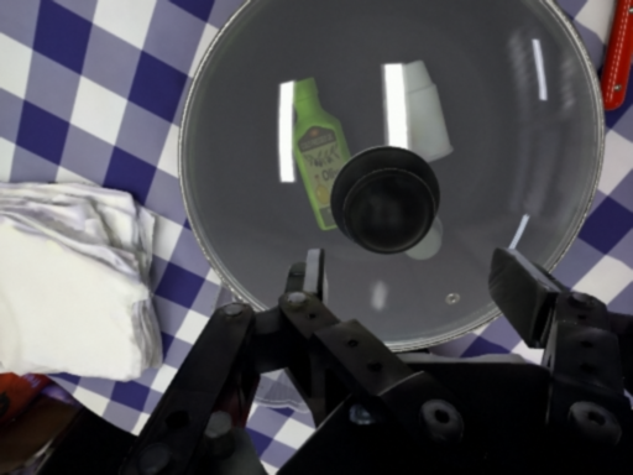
The along-axis distance from the fingertips to the surface at (301,442) works out to 19.7 centimeters.
The gripper's remaining advance to be level with the surface at (140,192) is 19.2 centimeters.
Measured sideways from the fingers, the position of the surface at (9,245) is 31.5 centimeters to the left.
